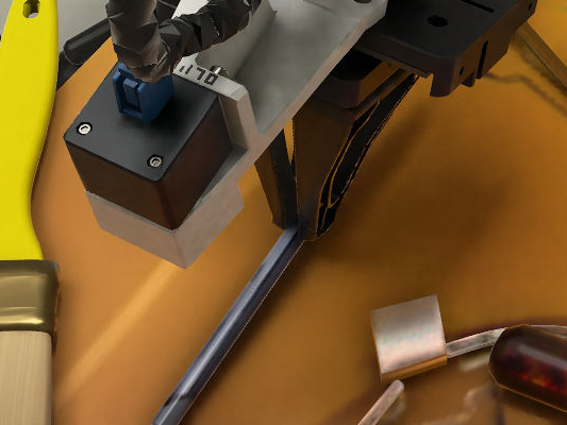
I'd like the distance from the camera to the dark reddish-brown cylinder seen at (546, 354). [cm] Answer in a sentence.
The dark reddish-brown cylinder seen at (546, 354) appears at a camera distance of 51.4 cm.
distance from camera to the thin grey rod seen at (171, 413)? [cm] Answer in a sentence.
Along the camera's viewing axis, the thin grey rod seen at (171, 413) is 52.5 cm out.
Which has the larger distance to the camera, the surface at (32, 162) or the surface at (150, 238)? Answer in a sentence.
Between the surface at (32, 162) and the surface at (150, 238), the greater distance from the camera belongs to the surface at (32, 162).
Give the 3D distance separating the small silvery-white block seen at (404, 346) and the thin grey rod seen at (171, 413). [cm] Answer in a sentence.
The segment joining the small silvery-white block seen at (404, 346) and the thin grey rod seen at (171, 413) has a length of 7.3 cm.
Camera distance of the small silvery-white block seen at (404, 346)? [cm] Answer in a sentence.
Seen from the camera, the small silvery-white block seen at (404, 346) lies at a depth of 53.0 cm.
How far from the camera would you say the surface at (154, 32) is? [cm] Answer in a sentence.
Relative to the camera, the surface at (154, 32) sits at a depth of 36.4 cm.
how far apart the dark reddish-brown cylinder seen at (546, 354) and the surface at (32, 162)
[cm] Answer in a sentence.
The straight-line distance between the dark reddish-brown cylinder seen at (546, 354) and the surface at (32, 162) is 18.4 cm.
